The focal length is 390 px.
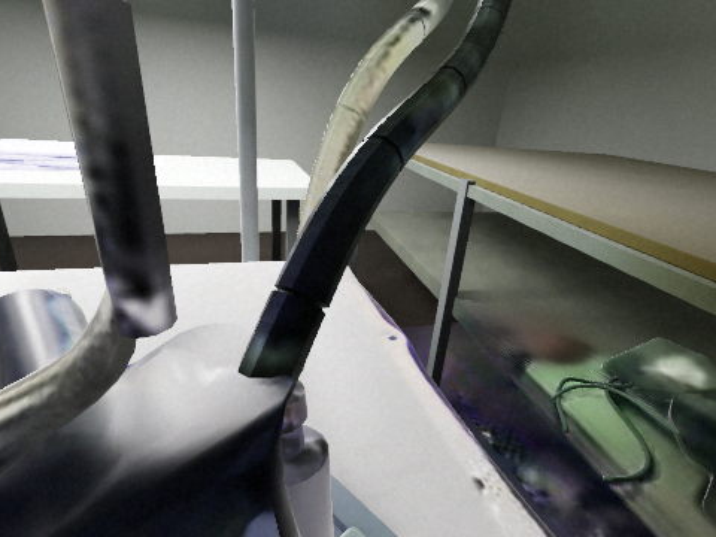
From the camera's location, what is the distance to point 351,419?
0.963 feet

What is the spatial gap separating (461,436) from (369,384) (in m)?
0.084

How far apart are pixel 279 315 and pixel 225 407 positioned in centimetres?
1.8

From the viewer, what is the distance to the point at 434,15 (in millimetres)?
125

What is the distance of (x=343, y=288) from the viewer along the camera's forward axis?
50.3 cm

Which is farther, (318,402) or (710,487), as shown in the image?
(710,487)

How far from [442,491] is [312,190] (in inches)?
8.62

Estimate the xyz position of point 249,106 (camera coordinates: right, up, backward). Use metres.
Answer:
(-0.143, 0.214, -0.519)

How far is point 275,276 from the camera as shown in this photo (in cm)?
52.0

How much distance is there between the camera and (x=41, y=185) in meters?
1.022

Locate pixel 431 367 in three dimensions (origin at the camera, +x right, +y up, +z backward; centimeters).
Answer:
(25.1, -33.9, -133.2)

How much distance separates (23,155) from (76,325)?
4.496 ft

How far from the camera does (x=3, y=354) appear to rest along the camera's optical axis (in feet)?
0.344

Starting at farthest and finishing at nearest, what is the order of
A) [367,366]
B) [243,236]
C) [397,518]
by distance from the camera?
[243,236]
[367,366]
[397,518]

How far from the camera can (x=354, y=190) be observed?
0.264 feet

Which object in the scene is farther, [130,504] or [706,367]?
[706,367]

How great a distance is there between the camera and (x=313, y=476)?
118 millimetres

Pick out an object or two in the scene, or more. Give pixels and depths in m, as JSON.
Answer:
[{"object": "dark iron cable", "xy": [330, 225], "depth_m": 0.077}]
